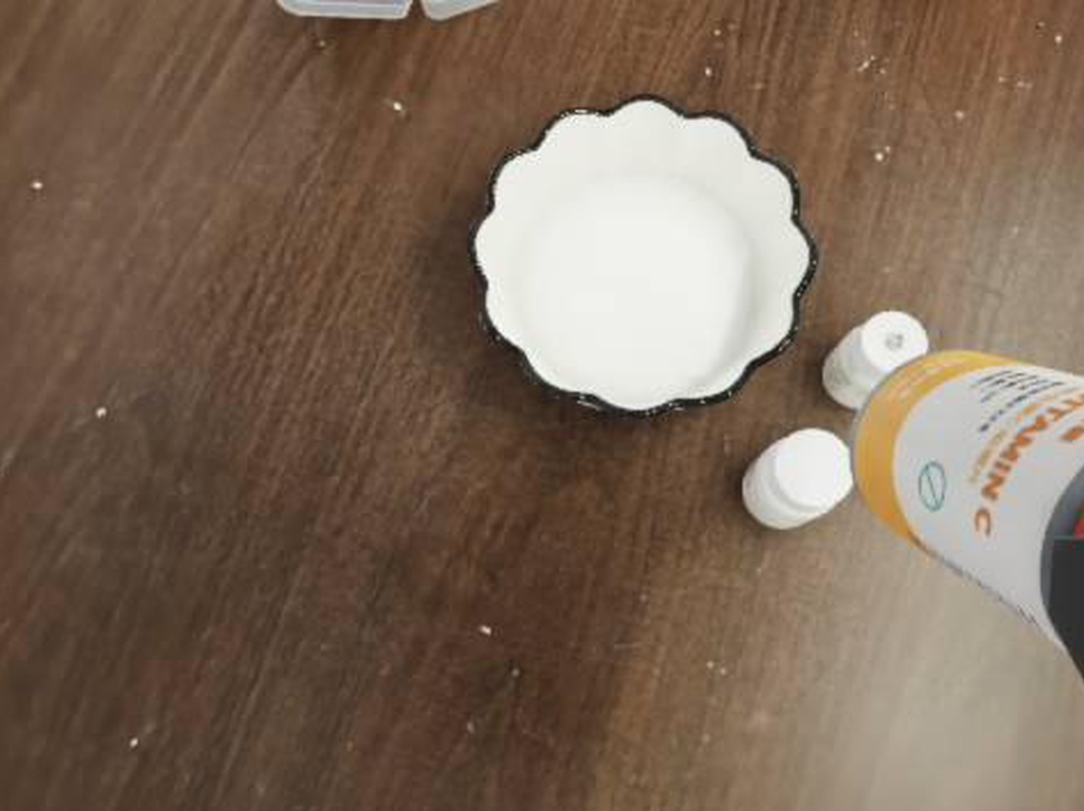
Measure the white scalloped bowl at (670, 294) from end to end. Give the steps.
Actual span ≈ 13.5 cm
Edge pixels: (479, 289), (801, 223)
Span in the image = sqrt((801 - 479)^2 + (289 - 223)^2) = 329 px
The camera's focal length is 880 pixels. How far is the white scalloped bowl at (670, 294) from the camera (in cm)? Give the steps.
Depth = focal length * actual span / span in the image = 880 * 13.5 / 329 = 36.1 cm
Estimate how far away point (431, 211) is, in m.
0.413
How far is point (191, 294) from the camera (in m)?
0.409
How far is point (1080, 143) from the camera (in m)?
0.407
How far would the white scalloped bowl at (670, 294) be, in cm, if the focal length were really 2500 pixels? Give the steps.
Depth = focal length * actual span / span in the image = 2500 * 13.5 / 329 = 102.6 cm
